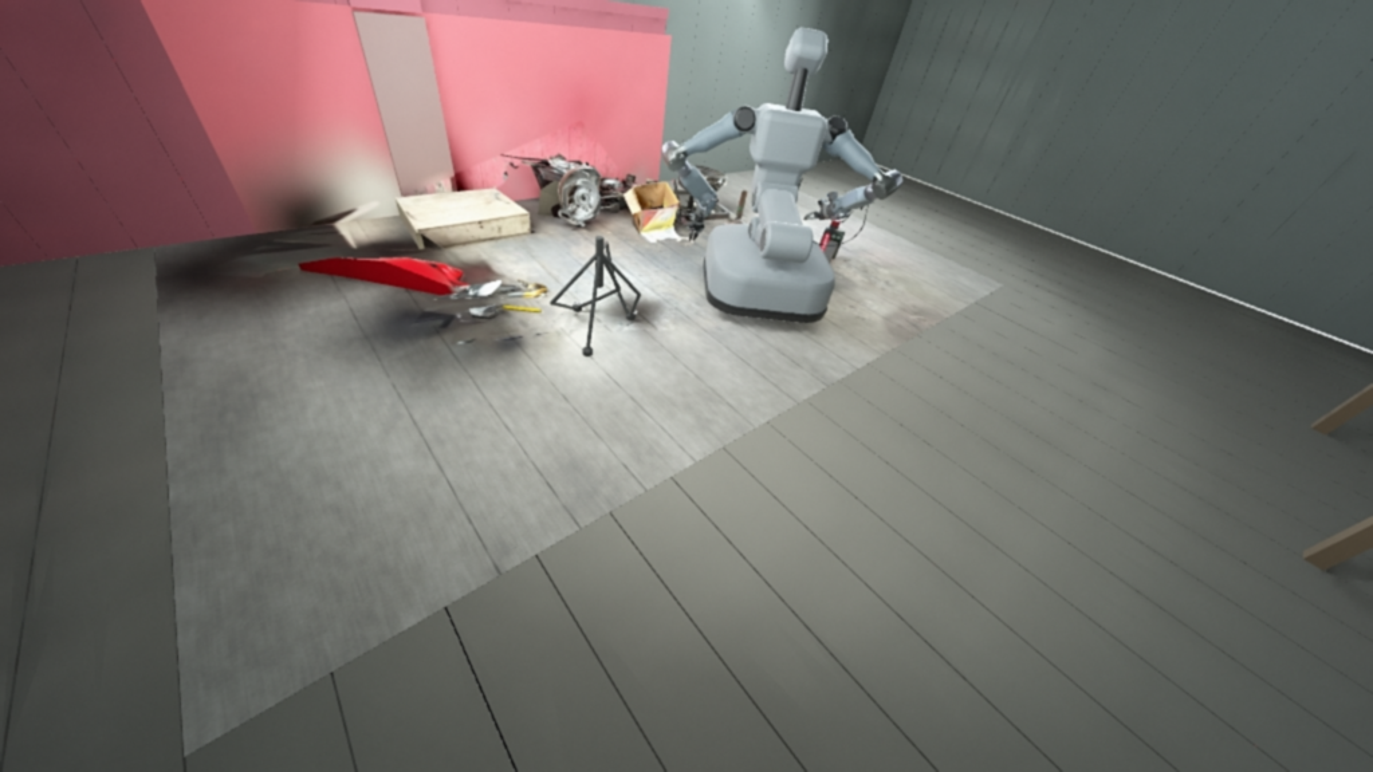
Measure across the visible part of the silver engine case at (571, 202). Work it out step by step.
Physical size ≈ 31.0 cm
Edges: (558, 215), (597, 180)
Apparent size = √((597 − 558)² + (215 − 180)²) = 52 px
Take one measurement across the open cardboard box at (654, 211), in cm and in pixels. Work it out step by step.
Physical size ≈ 33.2 cm
Edges: (647, 183), (661, 239)
Apparent size = √((661 − 647)² + (239 − 183)²) = 58 px
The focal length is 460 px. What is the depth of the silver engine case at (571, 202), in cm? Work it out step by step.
Distance from the camera = focal length × physical size / apparent size = 460 × 31.0 / 52 = 274.2 cm
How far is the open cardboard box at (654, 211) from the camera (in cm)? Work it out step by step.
Distance from the camera = focal length × physical size / apparent size = 460 × 33.2 / 58 = 263.3 cm
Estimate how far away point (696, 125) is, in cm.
342.5
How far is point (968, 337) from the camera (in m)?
2.359
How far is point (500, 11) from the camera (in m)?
2.296
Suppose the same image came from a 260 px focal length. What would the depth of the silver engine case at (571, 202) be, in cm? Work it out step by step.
Distance from the camera = focal length × physical size / apparent size = 260 × 31.0 / 52 = 155.0 cm
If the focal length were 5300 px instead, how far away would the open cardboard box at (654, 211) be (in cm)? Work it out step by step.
Distance from the camera = focal length × physical size / apparent size = 5300 × 33.2 / 58 = 3033.8 cm
